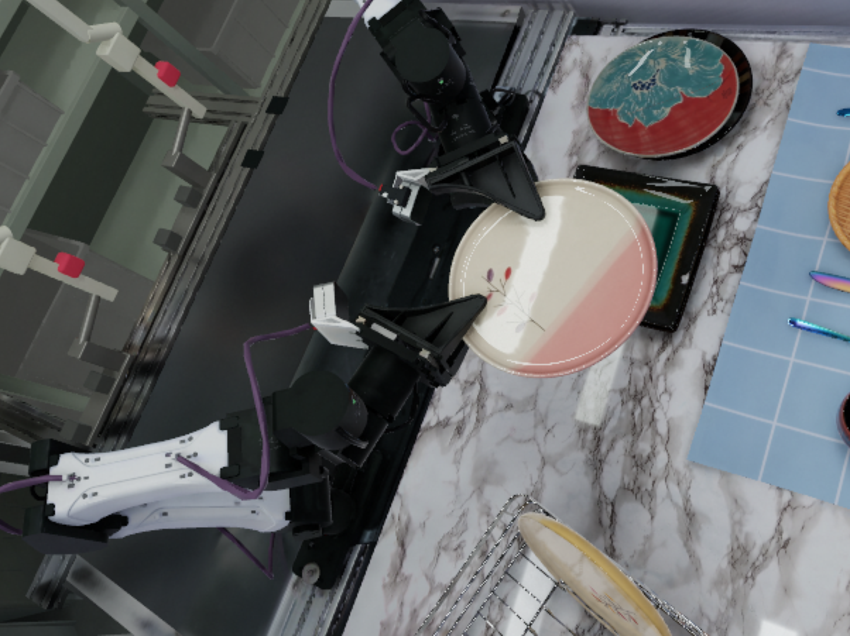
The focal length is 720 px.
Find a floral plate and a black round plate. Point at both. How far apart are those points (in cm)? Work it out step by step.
Floral plate: pixel (686, 107), depth: about 104.4 cm
Black round plate: pixel (739, 54), depth: about 103.4 cm
Offset in the image plane: about 10.4 cm
Depth offset = 104.4 - 103.4 = 1.0 cm
Straight-line distance = sqrt(offset in the image plane^2 + depth offset^2) = sqrt(10.4^2 + 1.0^2) = 10.4 cm
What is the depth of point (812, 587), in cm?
79.2
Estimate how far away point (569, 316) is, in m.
0.694
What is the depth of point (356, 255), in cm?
120.9
